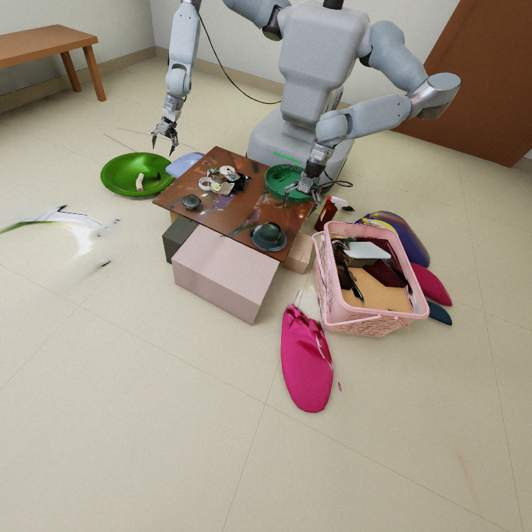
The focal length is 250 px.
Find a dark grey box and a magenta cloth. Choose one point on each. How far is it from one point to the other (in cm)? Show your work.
Dark grey box: at (179, 228), depth ≈ 106.4 cm
Magenta cloth: at (300, 334), depth ≈ 98.5 cm
Offset across the image ≈ 64.2 cm
Depth offset = 106.4 - 98.5 = 7.9 cm
Distance = sqrt(offset across the image^2 + depth offset^2) = sqrt(64.2^2 + 7.9^2) = 64.7 cm
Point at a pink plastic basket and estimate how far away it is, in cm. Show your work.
Pixel: (330, 320)
Edge pixels: (361, 223), (378, 337)
Size in the image = sqrt((378 - 361)^2 + (337 - 223)^2) = 115 px
Real size ≈ 47.0 cm
Depth = focal length * real size / size in the image = 250 * 47.0 / 115 = 102.2 cm
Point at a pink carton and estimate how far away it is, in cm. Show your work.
Pixel: (250, 276)
Edge pixels: (176, 251), (265, 293)
Size in the image = sqrt((265 - 176)^2 + (293 - 251)^2) = 98 px
Real size ≈ 37.7 cm
Depth = focal length * real size / size in the image = 250 * 37.7 / 98 = 96.2 cm
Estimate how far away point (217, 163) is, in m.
1.36
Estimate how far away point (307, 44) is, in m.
1.00
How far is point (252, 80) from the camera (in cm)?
247.9
